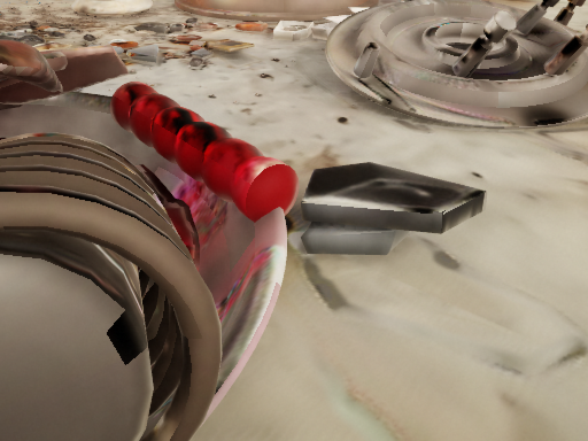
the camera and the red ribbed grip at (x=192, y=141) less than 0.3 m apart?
Yes
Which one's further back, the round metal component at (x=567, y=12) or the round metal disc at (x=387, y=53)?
The round metal component
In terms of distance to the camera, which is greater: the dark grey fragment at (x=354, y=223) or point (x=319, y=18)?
Point (x=319, y=18)
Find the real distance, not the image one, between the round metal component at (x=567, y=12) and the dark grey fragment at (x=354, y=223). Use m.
0.299 m
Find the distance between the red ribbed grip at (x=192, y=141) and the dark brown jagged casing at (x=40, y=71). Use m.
0.046 m
